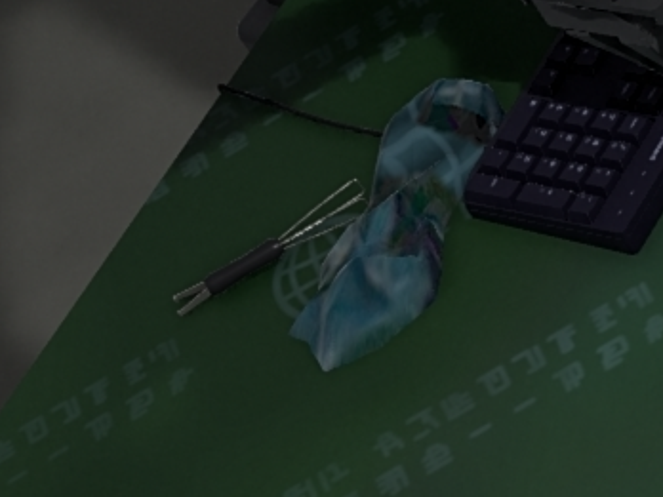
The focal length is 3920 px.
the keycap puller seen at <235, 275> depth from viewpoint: 7.6 ft
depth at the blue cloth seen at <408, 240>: 7.5 ft
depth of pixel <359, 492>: 7.2 ft
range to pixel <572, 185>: 7.3 ft
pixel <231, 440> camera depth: 7.4 ft
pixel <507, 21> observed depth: 7.7 ft
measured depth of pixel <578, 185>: 7.3 ft
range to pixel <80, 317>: 7.8 ft
